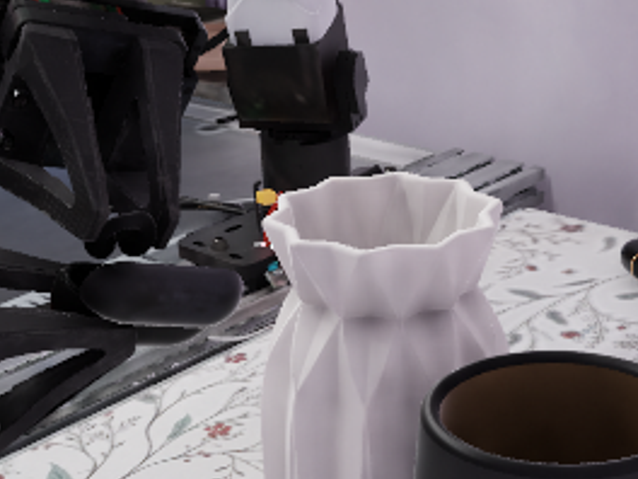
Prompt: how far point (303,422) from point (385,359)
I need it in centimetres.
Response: Around 3.4 cm

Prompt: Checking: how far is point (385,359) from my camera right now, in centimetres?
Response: Around 46.2 cm

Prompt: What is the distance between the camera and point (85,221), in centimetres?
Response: Around 56.8 cm

